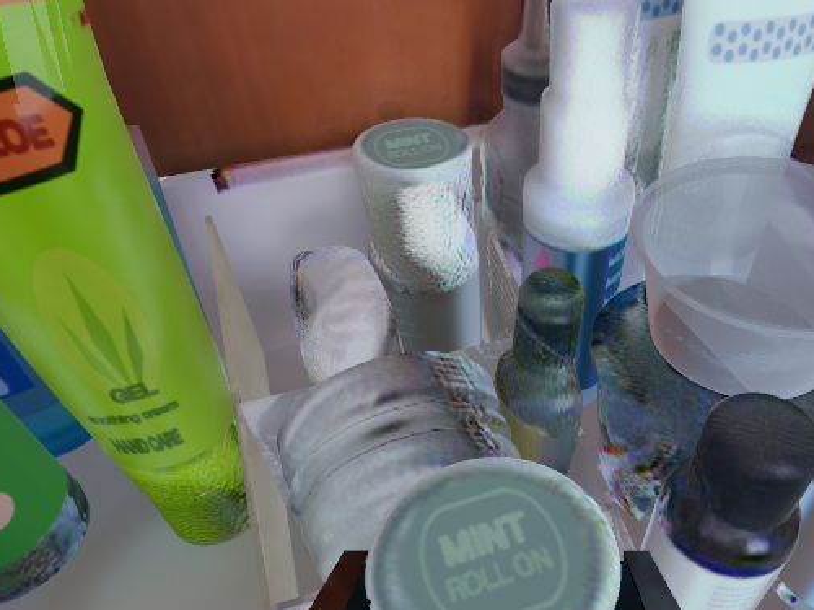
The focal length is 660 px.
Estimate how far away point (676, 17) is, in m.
0.169
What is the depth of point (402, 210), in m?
0.171
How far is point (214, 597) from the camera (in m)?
0.171
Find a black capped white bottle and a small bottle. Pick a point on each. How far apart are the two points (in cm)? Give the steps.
Black capped white bottle: pixel (717, 514), depth ≈ 11.9 cm
Small bottle: pixel (542, 407), depth ≈ 15.2 cm
Difference in the image plane ≈ 3.5 cm
Depth difference = 15.2 - 11.9 = 3.3 cm
Distance = √(difference in the image plane² + depth difference²) = √(3.5² + 3.3²) = 4.8 cm
